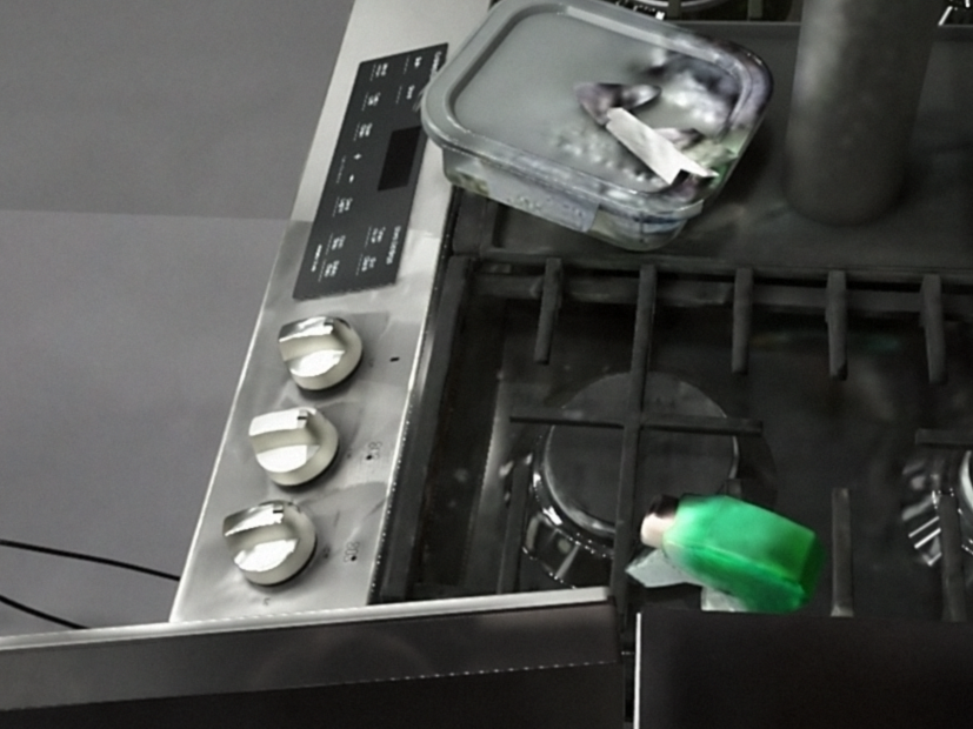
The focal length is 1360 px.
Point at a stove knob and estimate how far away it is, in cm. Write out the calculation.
Position in the image: (286, 434)
Edges: (257, 459), (336, 433)
Apparent span = √((336 - 257)² + (459 - 433)²) = 83 px
Actual span ≈ 5.1 cm
Distance from the camera = focal length × actual span / apparent span = 1360 × 5.1 / 83 = 83.6 cm
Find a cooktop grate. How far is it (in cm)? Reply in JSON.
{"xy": [490, 286], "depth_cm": 88.6}
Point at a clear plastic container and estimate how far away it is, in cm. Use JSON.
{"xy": [694, 145], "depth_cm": 83.0}
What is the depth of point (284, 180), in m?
2.320
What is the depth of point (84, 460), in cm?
201.1
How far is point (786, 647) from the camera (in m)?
0.466
